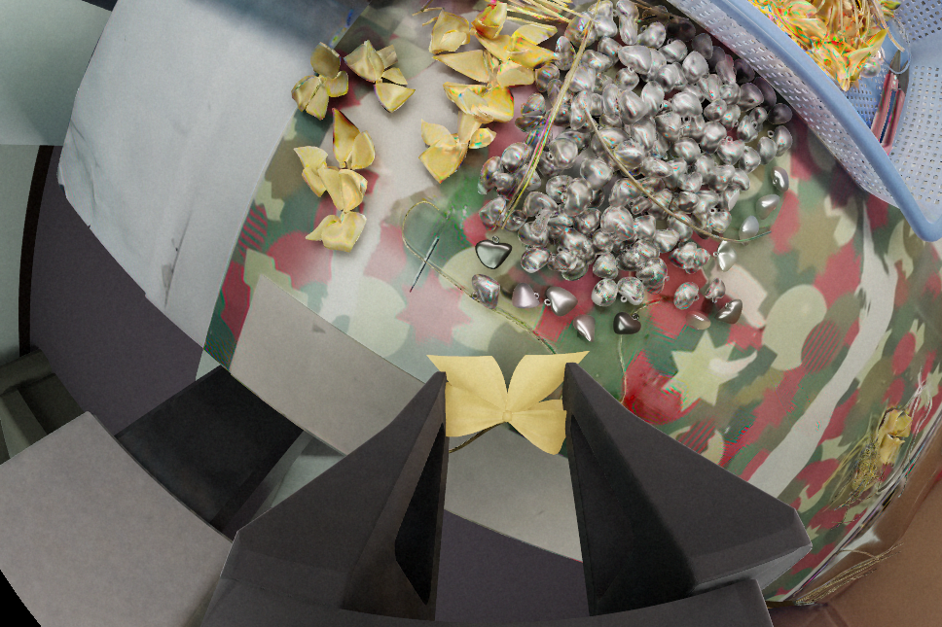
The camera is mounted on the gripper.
[request] Along the tool's pointing axis, how far past the tip is the yellow folded decoration near [503, 108]? (Unit: m) A rough figure will do. Digits only.
[reply] 0.11
[request] Along the tool's pointing axis, how far past the tip is the pale grey strip near [304, 375]? (Unit: m) A rough figure will do. Digits only.
[reply] 0.09
[request] Say whether the arm needs to shift left or right to align with the pale grey strip near [304, 375].
[reply] left
[request] wrist camera vertical offset from the gripper's centerline to the pale grey strip near [304, 375]
(Unit: m) A rough figure will do.
[reply] down by 0.08
[request] am I lined up on the yellow folded decoration near [503, 108] to within 0.03 m
True or false?
[reply] False.
